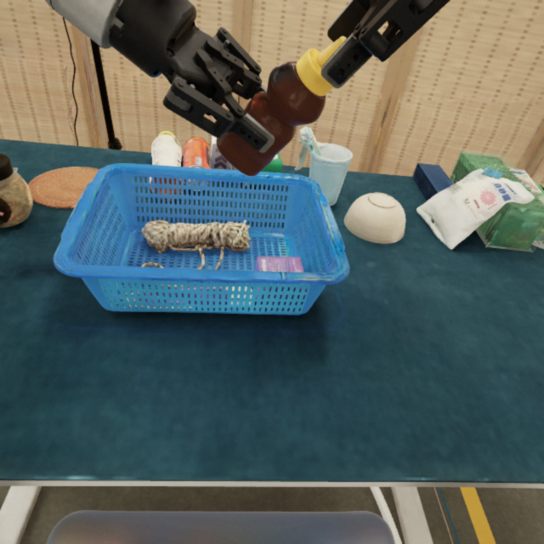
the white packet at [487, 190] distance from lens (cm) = 71
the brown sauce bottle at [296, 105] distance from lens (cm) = 36
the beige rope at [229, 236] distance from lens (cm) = 62
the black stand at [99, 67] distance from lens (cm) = 98
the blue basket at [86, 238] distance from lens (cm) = 50
